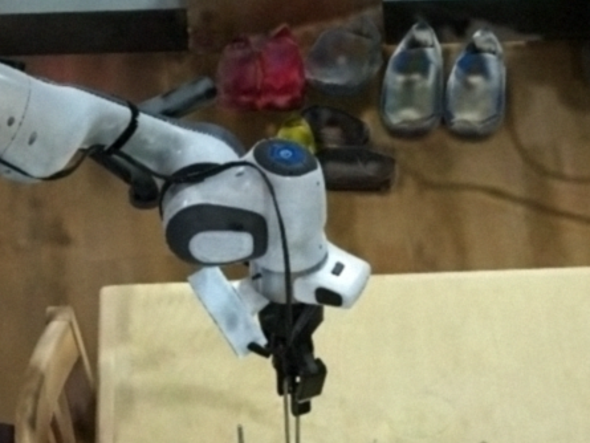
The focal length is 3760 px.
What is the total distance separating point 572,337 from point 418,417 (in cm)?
24.8

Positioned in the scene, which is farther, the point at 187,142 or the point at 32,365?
the point at 32,365

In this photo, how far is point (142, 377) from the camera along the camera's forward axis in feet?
15.59

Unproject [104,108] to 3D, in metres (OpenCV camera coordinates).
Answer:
(-0.206, -0.123, 4.072)

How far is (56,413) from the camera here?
4657mm

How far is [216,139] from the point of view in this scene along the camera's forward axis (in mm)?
4135

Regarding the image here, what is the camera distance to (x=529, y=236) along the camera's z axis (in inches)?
241.46

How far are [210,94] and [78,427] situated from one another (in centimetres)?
55.1

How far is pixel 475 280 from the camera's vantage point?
4.88 metres

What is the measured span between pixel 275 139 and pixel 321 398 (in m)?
0.71

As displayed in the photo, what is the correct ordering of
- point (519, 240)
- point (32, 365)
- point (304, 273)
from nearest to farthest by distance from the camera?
point (304, 273) → point (32, 365) → point (519, 240)

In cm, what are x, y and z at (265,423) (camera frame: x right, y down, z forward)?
(-3.6, 25.1, 467.6)

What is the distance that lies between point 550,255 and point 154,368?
145.9 centimetres

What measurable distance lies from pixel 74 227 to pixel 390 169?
53.0cm

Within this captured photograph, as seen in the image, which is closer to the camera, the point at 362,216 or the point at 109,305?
the point at 109,305

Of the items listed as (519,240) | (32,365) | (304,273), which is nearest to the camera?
(304,273)

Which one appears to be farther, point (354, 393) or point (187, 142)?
point (354, 393)

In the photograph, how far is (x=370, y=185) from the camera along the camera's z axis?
6.23 meters

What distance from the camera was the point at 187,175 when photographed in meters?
4.07

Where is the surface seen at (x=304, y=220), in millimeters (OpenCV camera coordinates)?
(10, -1, 4064)

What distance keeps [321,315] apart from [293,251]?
0.390 feet

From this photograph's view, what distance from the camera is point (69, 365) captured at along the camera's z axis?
184.77 inches

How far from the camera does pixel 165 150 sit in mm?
4131
